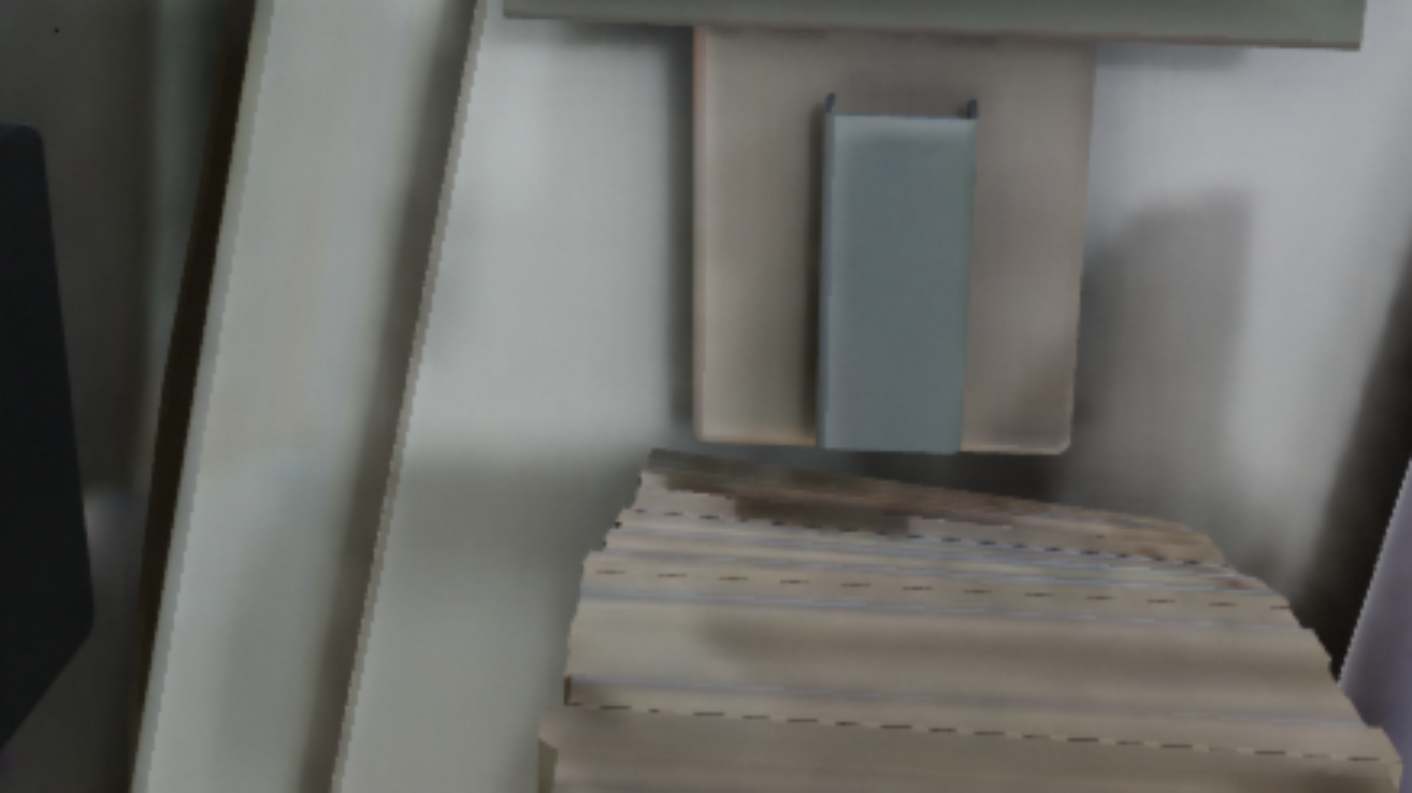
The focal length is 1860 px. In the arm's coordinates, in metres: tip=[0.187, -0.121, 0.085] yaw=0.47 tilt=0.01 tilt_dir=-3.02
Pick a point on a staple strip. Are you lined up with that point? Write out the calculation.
Staple strip: at (907, 169)
Going straight down, the gripper lands at: (905, 140)
Offset right in the picture ≈ 0.000 m
Offset up in the picture ≈ -0.002 m
Picture right, in the arm's axes = (cos(yaw), sin(yaw)) = (cos(0.47), sin(0.47)) = (0.892, 0.453)
Picture up, in the arm's axes = (-sin(yaw), cos(yaw)) = (-0.453, 0.892)
Move = offset right * picture right + offset up * picture up = 0.000 * (0.892, 0.453) + (-0.002) * (-0.453, 0.892) = (0.001, -0.002) m
Goal = tip + move = (0.187, -0.121) + (0.001, -0.002) = (0.188, -0.123) m
Distance to move = sqrt(0.001^2 + (-0.002)^2) = 0.002 m
Lined up (within 0.02 m)? 0.002 < 0.02, so yes
